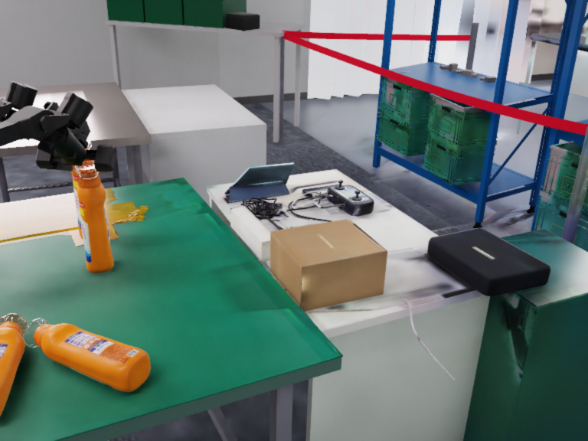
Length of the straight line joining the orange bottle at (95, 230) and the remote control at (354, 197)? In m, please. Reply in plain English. The segment joining the orange bottle at (95, 230) and the remote control at (354, 197) has a length of 0.9 metres.
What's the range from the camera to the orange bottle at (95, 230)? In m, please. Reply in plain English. From where the picture was taken, the orange bottle at (95, 230) is about 1.6 metres away.
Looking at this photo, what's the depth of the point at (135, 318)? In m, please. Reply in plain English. The point at (135, 318) is at a depth of 1.4 metres.
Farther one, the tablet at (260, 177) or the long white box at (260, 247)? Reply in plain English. Comparing the tablet at (260, 177) with the long white box at (260, 247), the object at greater depth is the tablet.
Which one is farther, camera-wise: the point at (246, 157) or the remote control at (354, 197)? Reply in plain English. Between the point at (246, 157) and the remote control at (354, 197), the more distant from the lens is the point at (246, 157).
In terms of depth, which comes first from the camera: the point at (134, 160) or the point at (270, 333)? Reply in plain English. In this photo, of the point at (134, 160) and the point at (270, 333), the one closer to the camera is the point at (270, 333).
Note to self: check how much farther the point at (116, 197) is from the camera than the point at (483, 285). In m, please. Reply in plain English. With the point at (483, 285) set to zero depth, the point at (116, 197) sits at 0.5 metres.
